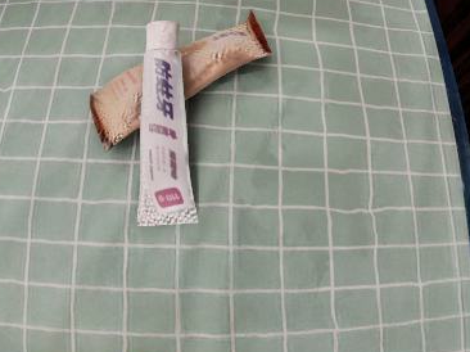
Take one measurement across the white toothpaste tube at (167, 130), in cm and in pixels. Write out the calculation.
Actual span ~ 15.5 cm
Edges: (167, 48), (167, 224)
Span in pixels = 224 - 48 = 176 px
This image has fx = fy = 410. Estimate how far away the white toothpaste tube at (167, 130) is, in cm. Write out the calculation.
Distance = focal length * actual span / span in pixels = 410 * 15.5 / 176 = 36.1 cm
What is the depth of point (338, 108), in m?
0.43
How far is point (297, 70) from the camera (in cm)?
43.6
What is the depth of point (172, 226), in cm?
35.9
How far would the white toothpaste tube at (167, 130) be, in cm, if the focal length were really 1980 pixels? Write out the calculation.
Distance = focal length * actual span / span in pixels = 1980 * 15.5 / 176 = 174.4 cm
